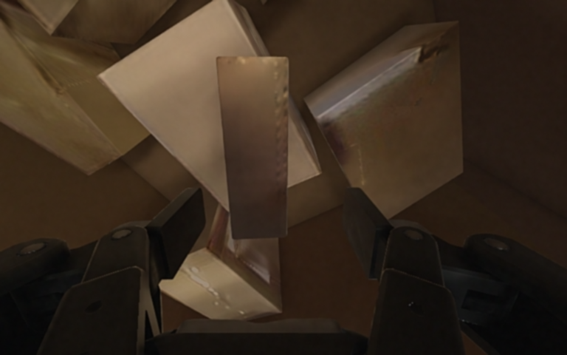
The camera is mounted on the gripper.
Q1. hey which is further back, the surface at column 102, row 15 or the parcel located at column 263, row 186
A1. It's the surface at column 102, row 15.

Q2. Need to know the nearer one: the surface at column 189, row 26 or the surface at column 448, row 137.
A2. The surface at column 189, row 26 is closer to the camera.

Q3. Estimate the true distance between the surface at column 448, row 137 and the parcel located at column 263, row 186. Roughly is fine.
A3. approx 12in

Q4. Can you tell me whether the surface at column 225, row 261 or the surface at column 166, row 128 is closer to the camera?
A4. It looks like the surface at column 166, row 128 is nearer.

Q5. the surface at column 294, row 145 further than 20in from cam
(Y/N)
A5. N

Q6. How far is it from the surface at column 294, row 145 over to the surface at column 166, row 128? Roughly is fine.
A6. About 6in, straight-line.

